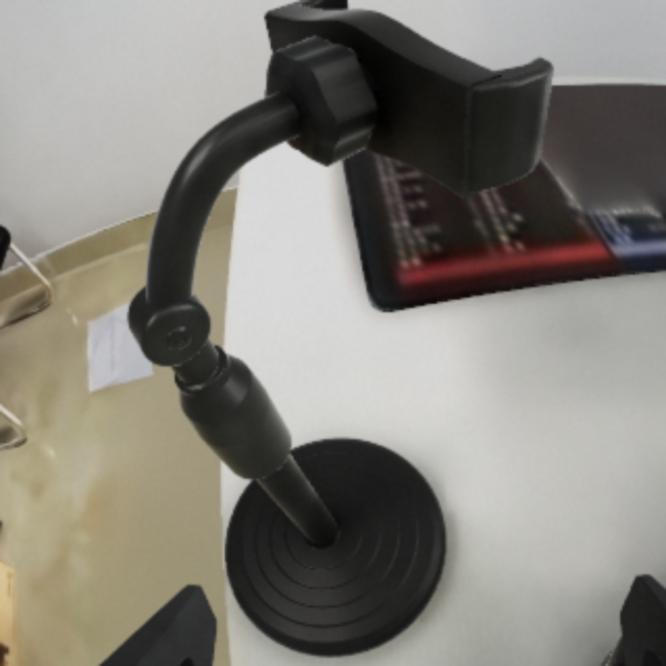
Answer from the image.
Depth check: which is nearer the camera, the black desk stand seen at [381, 535] or the spot at [417, 65]? Answer: Between the black desk stand seen at [381, 535] and the spot at [417, 65], the lens is nearest to the spot at [417, 65].
I need the actual distance from the spot at [248, 275] to the black desk stand seen at [381, 535], not the on-screen one. Answer in centimeters. Answer: The real-world distance between the spot at [248, 275] and the black desk stand seen at [381, 535] is approximately 23.3 cm.
What depth does the camera see the spot at [219, 433] at? Answer in centimeters. Answer: The spot at [219, 433] appears at a camera distance of 13.9 cm.
In terms of depth, which comes first from the camera: the spot at [238, 261] or the spot at [554, 615]? Answer: Weighing the spot at [238, 261] against the spot at [554, 615] for camera distance, the nearer is the spot at [554, 615].
If you measured from the camera, would the spot at [248, 275] or the spot at [163, 96] be closer? Answer: Measured from the camera, the closer of the spot at [248, 275] and the spot at [163, 96] is the spot at [248, 275].
Give the depth of the spot at [369, 177] relative to the camera. Answer in centimeters. Answer: Relative to the camera, the spot at [369, 177] sits at a depth of 44.1 cm.
Judging from the image, how far is the spot at [219, 433] from the spot at [163, 96]? Answer in centimeters. Answer: distance from the spot at [219, 433] to the spot at [163, 96] is roughly 149.8 cm
